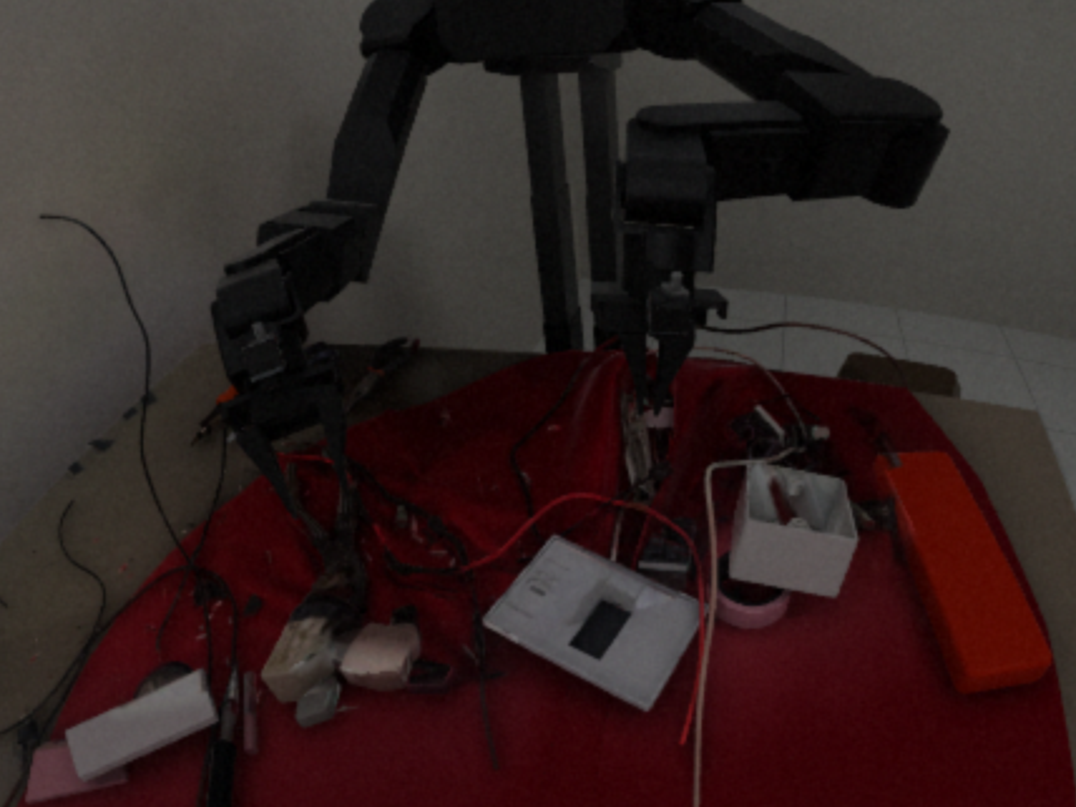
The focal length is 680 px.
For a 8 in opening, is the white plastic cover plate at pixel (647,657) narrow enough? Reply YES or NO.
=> YES
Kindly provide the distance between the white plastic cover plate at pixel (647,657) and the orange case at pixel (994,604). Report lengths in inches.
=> 9.9 in
